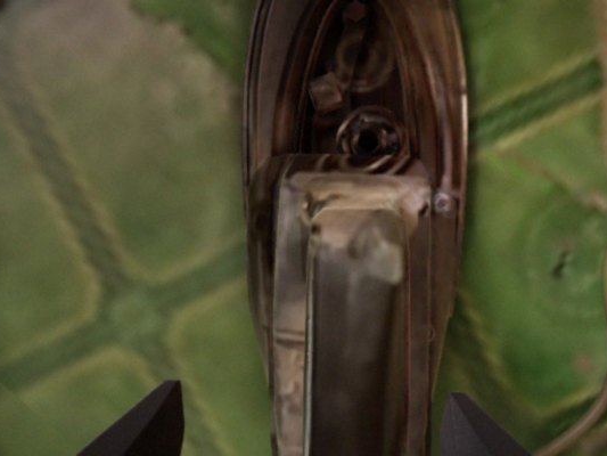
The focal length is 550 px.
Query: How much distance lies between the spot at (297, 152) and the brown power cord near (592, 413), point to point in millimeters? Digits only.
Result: 191
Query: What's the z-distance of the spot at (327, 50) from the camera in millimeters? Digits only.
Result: 244
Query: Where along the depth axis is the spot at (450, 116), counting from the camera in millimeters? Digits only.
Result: 243
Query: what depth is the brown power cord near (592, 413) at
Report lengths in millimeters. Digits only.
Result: 263
